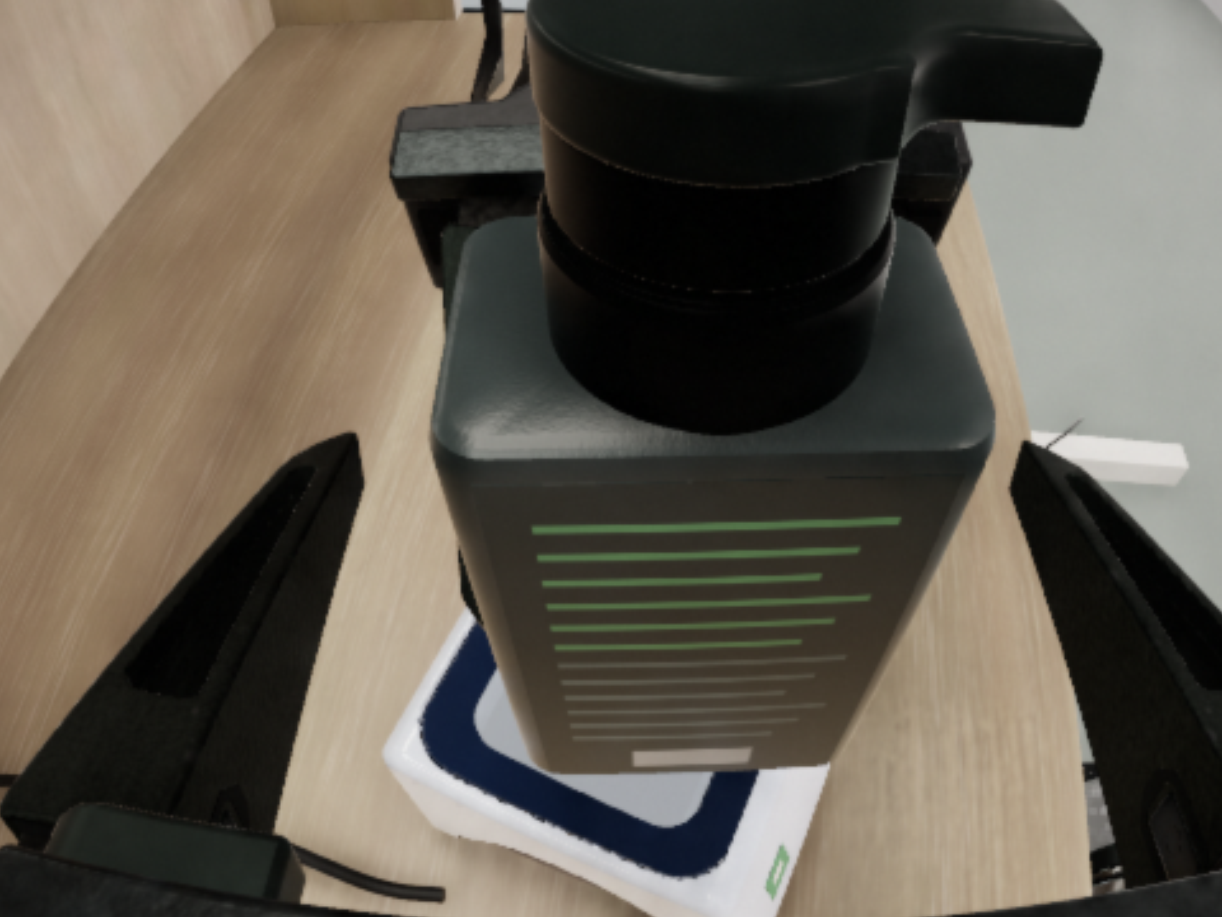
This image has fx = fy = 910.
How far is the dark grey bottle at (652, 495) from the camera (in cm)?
9.5
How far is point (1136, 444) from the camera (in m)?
1.208
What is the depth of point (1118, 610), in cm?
9.5
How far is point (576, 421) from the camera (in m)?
0.089
